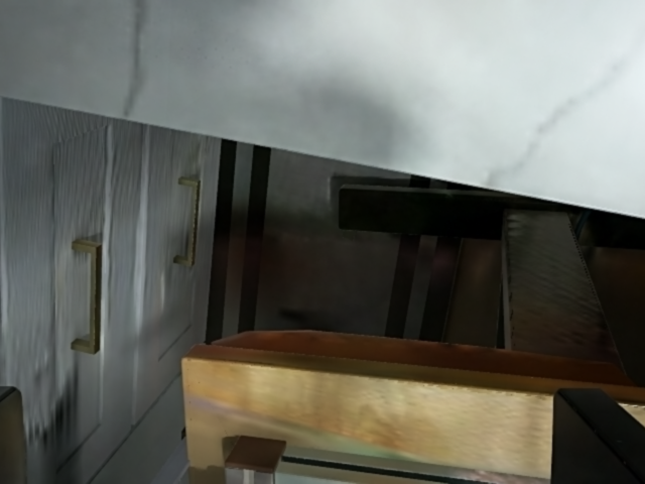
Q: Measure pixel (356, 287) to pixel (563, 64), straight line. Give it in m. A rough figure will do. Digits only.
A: 1.05
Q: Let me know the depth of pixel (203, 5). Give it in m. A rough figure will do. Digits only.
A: 0.28
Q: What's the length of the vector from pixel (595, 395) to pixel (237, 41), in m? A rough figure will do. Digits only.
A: 0.21
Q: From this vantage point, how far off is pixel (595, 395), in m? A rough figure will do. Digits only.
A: 0.11
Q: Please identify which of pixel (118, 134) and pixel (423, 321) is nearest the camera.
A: pixel (118, 134)
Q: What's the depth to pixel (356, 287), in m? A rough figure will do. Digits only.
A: 1.30
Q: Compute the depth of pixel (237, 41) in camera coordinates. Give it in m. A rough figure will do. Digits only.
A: 0.28
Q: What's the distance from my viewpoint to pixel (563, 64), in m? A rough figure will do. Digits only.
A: 0.26
